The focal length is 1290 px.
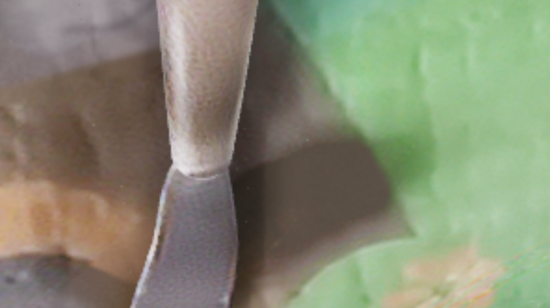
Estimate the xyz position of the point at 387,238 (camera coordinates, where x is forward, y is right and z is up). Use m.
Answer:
(0.366, 0.032, -0.024)

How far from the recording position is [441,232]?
37.2 cm

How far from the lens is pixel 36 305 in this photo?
343 mm

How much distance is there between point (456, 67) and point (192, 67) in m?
0.081

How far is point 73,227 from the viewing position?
12.96 inches

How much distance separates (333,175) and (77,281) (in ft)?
0.238

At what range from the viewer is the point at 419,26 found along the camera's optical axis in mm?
320

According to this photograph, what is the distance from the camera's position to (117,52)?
0.299 metres

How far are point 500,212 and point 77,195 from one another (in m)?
0.125

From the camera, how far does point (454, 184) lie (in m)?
0.360

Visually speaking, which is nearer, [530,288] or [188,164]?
[188,164]

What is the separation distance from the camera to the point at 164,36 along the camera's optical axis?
28.2 centimetres

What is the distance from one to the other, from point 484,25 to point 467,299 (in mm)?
104

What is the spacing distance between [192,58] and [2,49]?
0.043 m

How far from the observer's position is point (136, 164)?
32.2 cm

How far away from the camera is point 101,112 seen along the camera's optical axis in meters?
0.308

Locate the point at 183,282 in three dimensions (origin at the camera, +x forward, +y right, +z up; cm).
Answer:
(34.3, -2.4, -3.4)

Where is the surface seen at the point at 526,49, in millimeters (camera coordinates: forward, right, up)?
(335, 66, 27)

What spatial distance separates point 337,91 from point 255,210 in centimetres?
4.1
